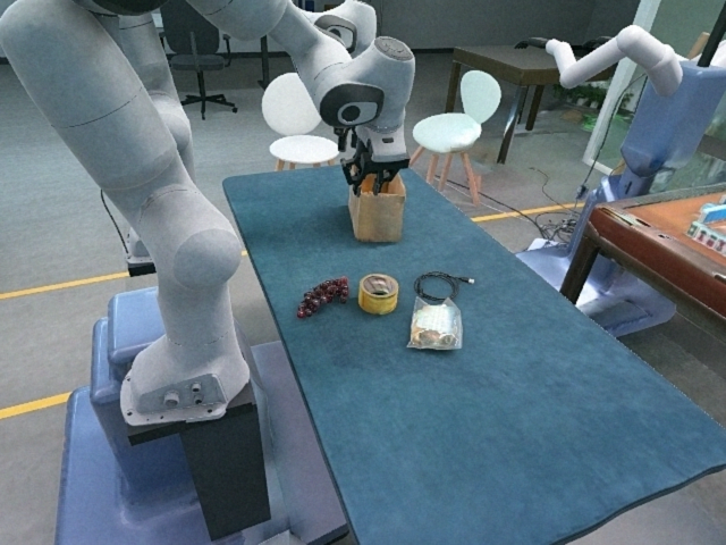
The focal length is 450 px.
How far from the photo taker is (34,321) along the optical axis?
6.668 ft

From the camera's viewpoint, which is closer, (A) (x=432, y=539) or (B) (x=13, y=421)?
(A) (x=432, y=539)

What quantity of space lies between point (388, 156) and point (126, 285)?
1926 mm

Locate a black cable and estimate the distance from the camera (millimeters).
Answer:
[472, 281], 1181 millimeters

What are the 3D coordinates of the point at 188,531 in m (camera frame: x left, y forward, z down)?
(0.409, 1.065, 0.609)

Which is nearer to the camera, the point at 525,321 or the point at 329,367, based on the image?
the point at 329,367

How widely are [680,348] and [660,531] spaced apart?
3.293ft

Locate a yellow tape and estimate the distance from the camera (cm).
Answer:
[387, 287], 111.1 cm

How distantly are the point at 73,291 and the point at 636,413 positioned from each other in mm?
2374

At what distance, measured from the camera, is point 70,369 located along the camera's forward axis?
182.5 centimetres

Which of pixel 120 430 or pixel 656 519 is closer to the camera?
pixel 120 430

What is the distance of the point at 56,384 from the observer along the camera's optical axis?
176.3 centimetres

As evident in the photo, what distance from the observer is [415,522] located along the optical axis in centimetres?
68.1

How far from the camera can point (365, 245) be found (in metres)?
1.303

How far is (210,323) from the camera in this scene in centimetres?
71.6

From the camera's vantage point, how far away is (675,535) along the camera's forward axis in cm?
142.7

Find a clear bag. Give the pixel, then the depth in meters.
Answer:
[444,320], 0.986 meters

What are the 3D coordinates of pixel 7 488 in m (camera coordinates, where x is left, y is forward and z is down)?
(1.121, 1.428, 0.681)

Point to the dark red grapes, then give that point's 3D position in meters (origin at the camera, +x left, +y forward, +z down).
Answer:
(312,296), at (0.119, 1.069, 0.058)

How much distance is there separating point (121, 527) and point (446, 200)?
4.287 feet

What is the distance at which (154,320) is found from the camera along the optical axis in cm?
96.0
